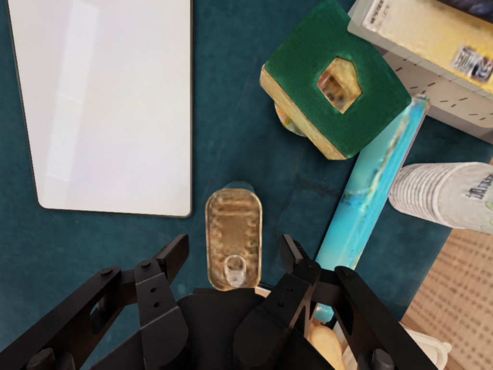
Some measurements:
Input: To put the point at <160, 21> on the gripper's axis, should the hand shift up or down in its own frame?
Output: In the end effector's frame, the vertical direction toward the point at <160, 21> is up.
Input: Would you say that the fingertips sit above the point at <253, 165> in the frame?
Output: No.
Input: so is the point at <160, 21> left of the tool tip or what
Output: yes
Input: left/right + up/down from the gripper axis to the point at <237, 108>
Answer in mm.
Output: To line the gripper up with the point at <237, 108> in its own frame, it should move 1 mm to the left and 148 mm up.
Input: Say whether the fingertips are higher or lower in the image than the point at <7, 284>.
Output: The fingertips are higher in the image.
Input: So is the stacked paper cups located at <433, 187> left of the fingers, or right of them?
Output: For the stacked paper cups located at <433, 187>, it's right.
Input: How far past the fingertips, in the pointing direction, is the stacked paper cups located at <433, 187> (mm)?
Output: Close to 25 mm.
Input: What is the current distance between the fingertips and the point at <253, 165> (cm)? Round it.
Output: About 11 cm.
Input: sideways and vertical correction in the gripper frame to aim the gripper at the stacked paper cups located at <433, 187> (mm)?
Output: The alignment correction needed for the stacked paper cups located at <433, 187> in the tool frame is 216 mm to the right and 48 mm up.
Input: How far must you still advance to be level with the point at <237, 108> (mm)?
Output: About 78 mm.
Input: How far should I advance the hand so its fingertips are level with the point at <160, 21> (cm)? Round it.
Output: 7 cm in the pointing direction.
